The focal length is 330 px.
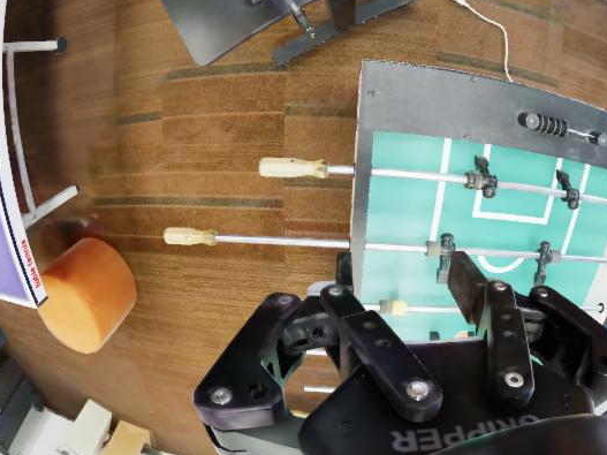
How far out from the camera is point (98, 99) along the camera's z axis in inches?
55.05

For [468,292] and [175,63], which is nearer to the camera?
[468,292]

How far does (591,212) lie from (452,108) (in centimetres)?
50.4

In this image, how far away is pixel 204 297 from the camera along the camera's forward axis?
70.20 inches

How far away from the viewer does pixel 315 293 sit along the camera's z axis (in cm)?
13.0

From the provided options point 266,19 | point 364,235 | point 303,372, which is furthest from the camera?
point 303,372

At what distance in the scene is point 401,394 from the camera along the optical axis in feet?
0.216

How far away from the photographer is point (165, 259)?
1716 mm

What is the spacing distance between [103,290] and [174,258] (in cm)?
44.2

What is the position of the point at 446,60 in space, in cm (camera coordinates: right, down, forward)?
(55.5, -70.0, 114.2)

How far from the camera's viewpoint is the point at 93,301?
1440mm

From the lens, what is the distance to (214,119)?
138.0cm

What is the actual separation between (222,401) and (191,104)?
1.505m

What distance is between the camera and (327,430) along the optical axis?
0.212 ft

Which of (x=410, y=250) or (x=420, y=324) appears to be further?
(x=420, y=324)

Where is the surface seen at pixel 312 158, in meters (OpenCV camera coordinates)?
(0.036, -0.296, 1.396)

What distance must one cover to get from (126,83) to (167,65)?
0.250 metres

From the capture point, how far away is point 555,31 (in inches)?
38.28

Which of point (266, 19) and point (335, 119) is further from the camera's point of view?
point (335, 119)

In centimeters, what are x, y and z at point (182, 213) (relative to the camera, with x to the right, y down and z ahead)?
(-60.9, -7.6, 158.8)

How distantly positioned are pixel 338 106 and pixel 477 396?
4.405ft

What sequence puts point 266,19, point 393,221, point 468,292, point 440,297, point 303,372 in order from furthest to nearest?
point 303,372 > point 440,297 > point 393,221 > point 266,19 > point 468,292

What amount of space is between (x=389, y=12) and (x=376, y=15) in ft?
0.291
